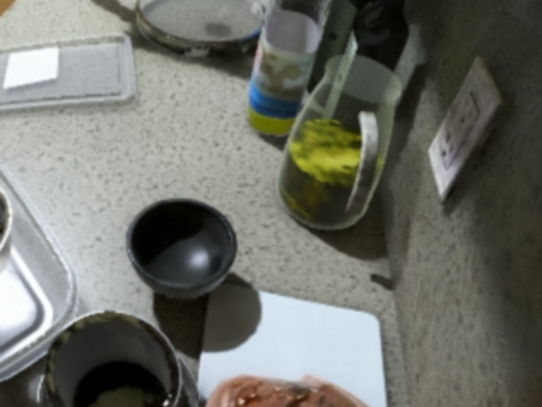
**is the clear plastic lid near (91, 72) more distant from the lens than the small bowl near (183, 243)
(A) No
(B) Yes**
B

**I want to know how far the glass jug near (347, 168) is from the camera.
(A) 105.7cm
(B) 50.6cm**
B

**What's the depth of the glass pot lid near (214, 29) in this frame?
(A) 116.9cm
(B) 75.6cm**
B

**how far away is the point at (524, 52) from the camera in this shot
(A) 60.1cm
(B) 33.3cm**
B

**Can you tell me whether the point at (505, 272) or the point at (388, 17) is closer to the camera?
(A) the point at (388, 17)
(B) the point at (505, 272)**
B

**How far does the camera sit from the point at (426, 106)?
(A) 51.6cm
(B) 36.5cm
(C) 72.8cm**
A

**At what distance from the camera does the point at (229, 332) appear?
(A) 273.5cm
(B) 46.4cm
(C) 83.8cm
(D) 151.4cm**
B

